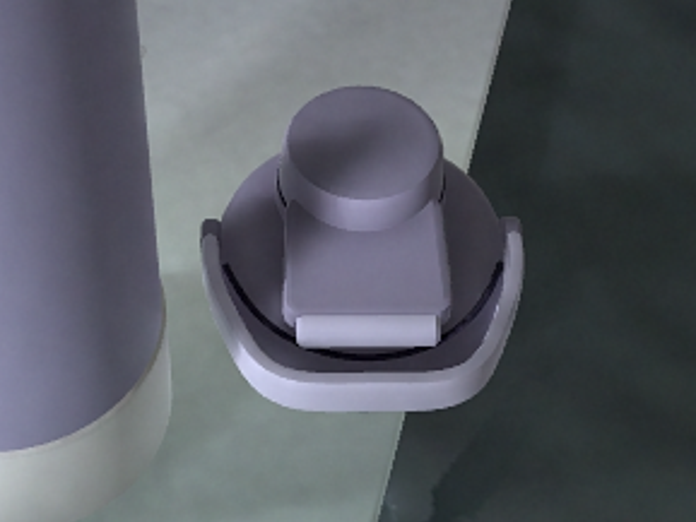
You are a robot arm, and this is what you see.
How far back from the lens is pixel (32, 13)? Answer in mm. Just the number.

247

How much distance separates the camera from the lavender bottle lid near (304, 263)? Answer in mm. Just the number.

376

how much further is pixel (220, 448) than pixel (136, 203) from the cam
Answer in mm. Just the number.

76

